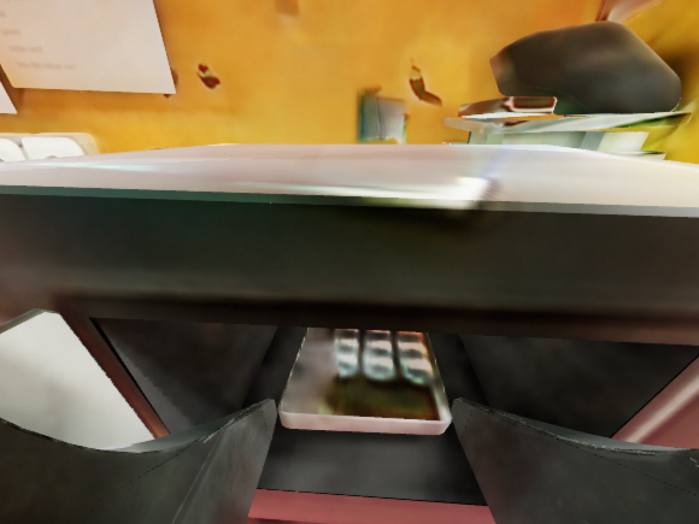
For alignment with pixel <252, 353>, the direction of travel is left.
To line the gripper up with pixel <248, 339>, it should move 6.4 cm left and 0.8 cm up.
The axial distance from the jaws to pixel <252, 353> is 3.3 cm.
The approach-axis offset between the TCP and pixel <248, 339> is 3.2 cm.
